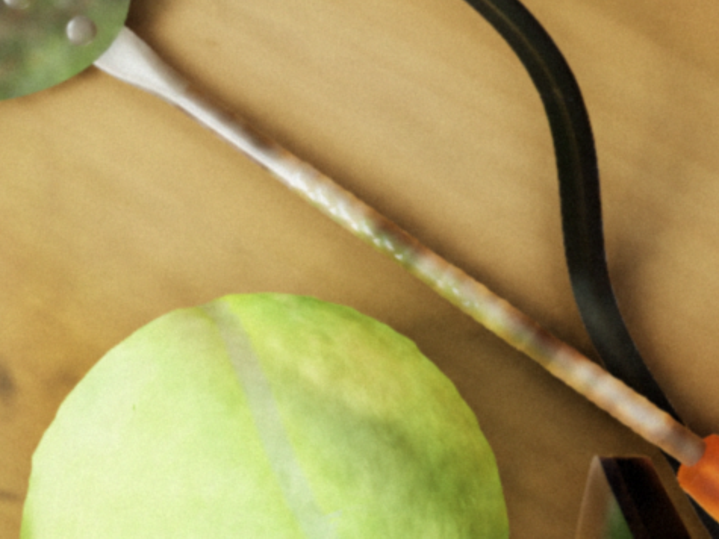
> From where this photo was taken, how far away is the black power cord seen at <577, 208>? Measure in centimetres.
16.0cm
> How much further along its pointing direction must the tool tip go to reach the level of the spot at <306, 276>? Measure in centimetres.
3.4cm
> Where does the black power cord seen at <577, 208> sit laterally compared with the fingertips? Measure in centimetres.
right 4.8cm
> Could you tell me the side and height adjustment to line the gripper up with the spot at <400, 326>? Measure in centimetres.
right 2.4cm; up 0.1cm
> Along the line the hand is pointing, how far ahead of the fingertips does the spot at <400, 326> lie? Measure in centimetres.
3.0cm
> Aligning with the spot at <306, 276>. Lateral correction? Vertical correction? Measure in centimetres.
right 0.9cm; up 0.8cm
